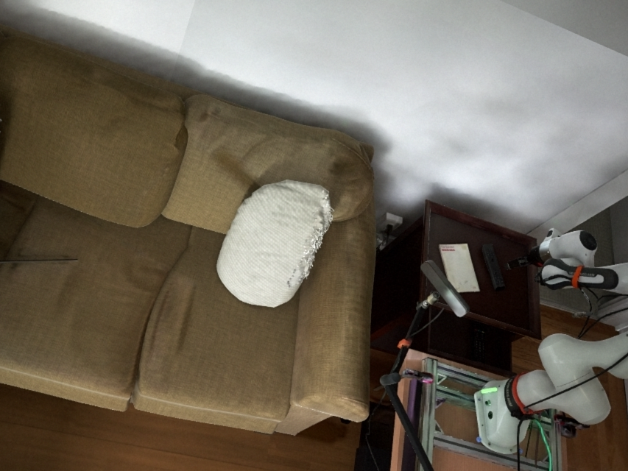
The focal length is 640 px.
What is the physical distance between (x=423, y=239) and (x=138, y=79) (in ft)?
3.674

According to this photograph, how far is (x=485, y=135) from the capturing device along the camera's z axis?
2.225 meters

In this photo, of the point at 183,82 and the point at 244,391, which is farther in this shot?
the point at 183,82

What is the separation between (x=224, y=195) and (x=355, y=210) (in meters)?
0.438

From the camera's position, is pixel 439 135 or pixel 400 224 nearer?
pixel 439 135

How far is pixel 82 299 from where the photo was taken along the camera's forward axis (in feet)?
6.375

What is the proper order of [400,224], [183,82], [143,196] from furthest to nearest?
[400,224] > [183,82] > [143,196]

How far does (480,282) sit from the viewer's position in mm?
2377

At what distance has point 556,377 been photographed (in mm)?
1753

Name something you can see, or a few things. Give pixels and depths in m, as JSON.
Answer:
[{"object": "pillow", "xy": [275, 270], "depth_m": 2.058}, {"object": "white booklet", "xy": [457, 263], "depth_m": 2.364}, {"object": "dark grey remote control", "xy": [487, 249], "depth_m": 2.426}]

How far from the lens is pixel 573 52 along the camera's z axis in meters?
1.862

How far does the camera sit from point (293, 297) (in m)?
2.230

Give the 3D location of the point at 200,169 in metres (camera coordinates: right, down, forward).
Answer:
(-0.360, -0.209, 2.037)

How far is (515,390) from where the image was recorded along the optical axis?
1900mm

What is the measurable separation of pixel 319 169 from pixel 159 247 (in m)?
0.590

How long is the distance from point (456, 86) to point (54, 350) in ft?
4.771

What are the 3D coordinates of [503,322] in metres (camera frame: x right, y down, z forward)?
(0.681, 0.314, 2.320)

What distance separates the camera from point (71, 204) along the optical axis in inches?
79.65
